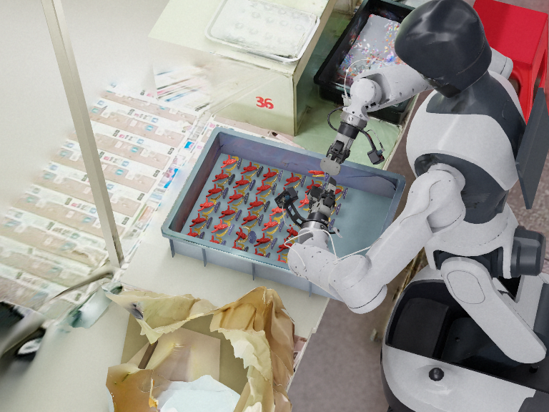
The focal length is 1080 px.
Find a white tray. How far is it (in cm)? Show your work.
Pixel: (232, 21)
Edges: (213, 14), (310, 40)
Size in pixels = √((310 − 213)² + (40 − 14)²) = 100 px
True size ≈ 31.2 cm
Depth = focal length × true size / size in pixels = 1080 × 31.2 / 100 = 337.0 cm
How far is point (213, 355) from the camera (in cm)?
292.5
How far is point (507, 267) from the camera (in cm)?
299.1
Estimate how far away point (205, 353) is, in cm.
292.7
